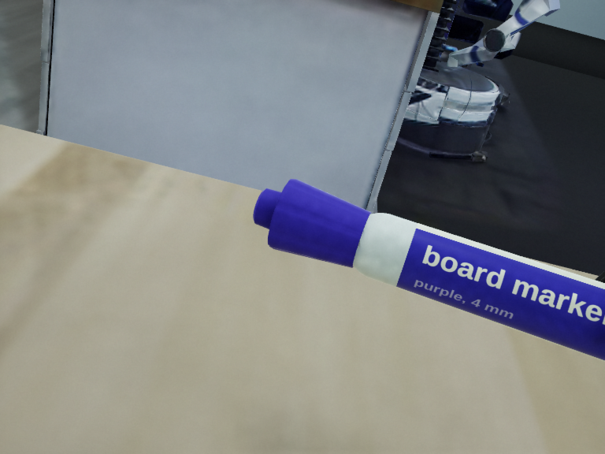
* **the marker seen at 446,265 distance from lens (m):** 0.16
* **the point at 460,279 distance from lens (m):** 0.16
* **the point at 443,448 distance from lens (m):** 0.20
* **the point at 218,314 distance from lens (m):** 0.23
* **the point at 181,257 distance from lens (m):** 0.26
